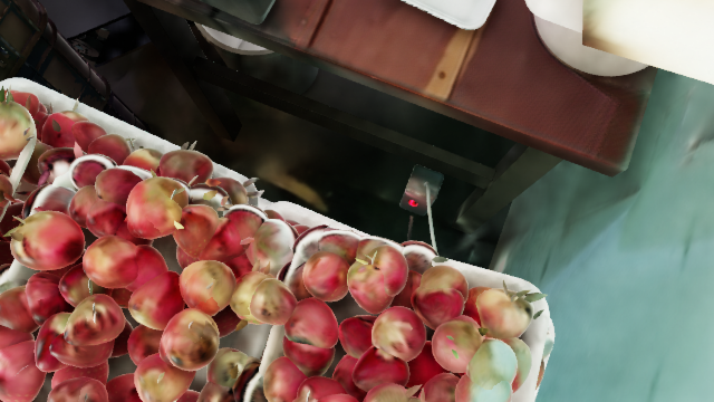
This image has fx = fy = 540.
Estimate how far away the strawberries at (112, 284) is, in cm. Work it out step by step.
True span: about 12.3 cm
Endpoints: (26, 284), (258, 284)
Span in the image = 258 - 26 = 232 px
Distance = focal length * true span / span in the image = 540 * 12.3 / 232 = 28.6 cm
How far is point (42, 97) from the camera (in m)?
0.385
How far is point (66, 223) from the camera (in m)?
0.294
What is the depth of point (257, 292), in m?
0.292
